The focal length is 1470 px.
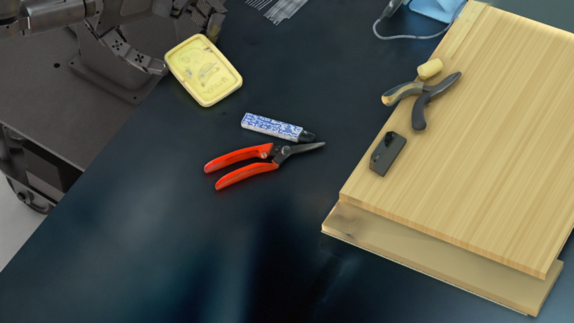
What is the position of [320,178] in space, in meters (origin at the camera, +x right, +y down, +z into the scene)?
(0.047, 0.023, 2.048)

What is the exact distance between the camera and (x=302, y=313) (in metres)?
1.900

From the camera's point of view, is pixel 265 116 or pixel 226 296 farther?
pixel 265 116

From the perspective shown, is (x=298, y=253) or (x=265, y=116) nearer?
(x=298, y=253)

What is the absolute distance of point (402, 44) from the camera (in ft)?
7.258

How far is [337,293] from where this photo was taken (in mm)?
1918

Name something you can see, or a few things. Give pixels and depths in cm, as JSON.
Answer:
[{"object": "blue patterned vape pen", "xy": [301, 135], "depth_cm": 208.5}, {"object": "yellow tray", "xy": [224, 77], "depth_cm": 216.5}, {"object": "pale yellow cylinder", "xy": [426, 72], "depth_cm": 210.4}, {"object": "red handled shears", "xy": [278, 152], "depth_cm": 207.2}, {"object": "grey charging cable", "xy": [429, 37], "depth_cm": 220.4}, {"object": "dark grey rectangular block", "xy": [385, 156], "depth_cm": 201.8}]

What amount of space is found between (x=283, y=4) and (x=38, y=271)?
60.0 centimetres

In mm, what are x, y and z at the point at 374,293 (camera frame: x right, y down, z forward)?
(114, 172, 1915)

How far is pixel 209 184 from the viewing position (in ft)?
6.726

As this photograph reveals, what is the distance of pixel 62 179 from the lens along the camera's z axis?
2.748 m

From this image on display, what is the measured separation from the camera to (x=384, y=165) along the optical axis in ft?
6.587

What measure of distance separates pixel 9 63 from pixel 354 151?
98.7 cm

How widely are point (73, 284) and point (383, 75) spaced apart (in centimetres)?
56.2

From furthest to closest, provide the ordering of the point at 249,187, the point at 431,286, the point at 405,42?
the point at 405,42
the point at 249,187
the point at 431,286

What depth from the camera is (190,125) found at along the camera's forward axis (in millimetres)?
2124

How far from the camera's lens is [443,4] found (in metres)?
2.238

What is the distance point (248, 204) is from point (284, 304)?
176 mm
